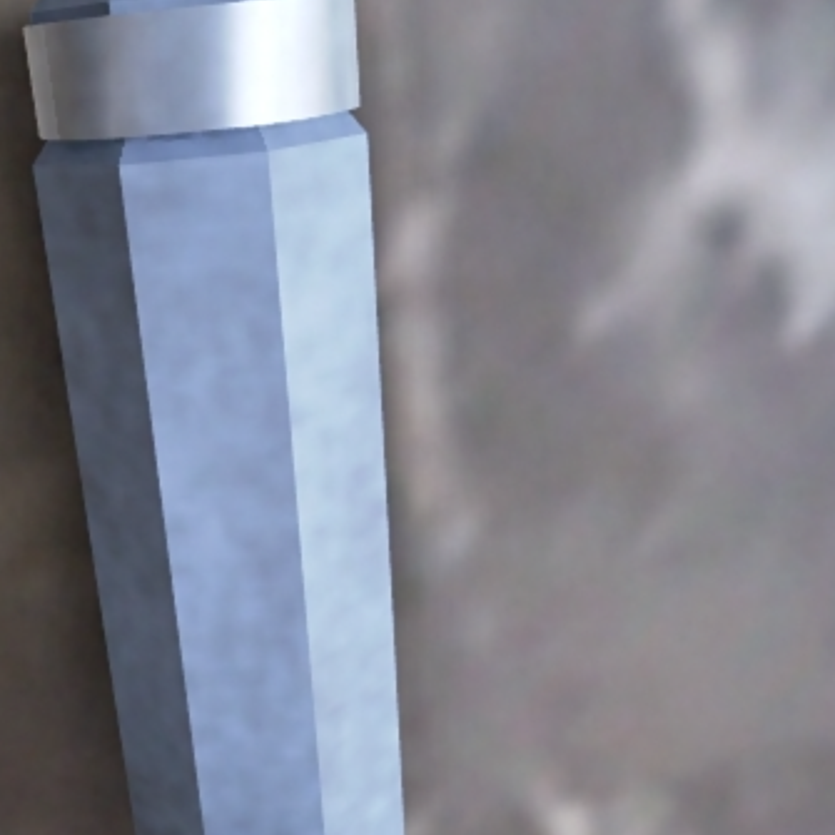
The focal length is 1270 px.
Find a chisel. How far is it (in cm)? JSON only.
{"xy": [243, 88], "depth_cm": 10.0}
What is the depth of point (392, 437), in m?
0.141
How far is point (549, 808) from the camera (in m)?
0.161
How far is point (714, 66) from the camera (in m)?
0.126
